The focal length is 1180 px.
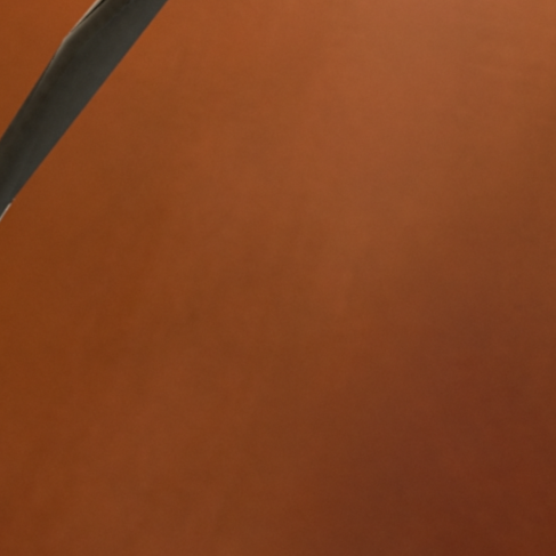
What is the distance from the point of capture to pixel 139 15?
0.12m

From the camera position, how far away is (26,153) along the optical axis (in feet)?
0.40

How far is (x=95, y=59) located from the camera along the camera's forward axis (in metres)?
0.12

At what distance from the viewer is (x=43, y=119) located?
0.12 meters

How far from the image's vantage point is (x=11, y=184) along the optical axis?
12.4cm

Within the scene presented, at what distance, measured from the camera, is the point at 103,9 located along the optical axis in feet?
0.40

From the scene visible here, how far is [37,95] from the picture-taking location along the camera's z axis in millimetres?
122

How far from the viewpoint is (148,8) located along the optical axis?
0.397 ft
